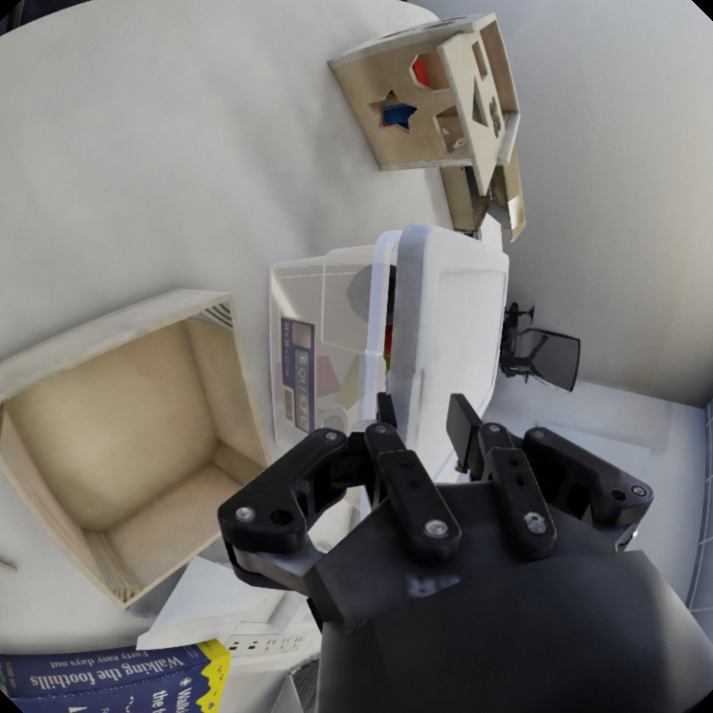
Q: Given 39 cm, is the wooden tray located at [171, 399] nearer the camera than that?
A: Yes
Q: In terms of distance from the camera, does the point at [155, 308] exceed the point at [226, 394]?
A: No
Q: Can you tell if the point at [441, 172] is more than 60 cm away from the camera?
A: No
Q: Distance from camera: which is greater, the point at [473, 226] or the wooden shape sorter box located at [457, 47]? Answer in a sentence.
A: The point at [473, 226] is the farther one.
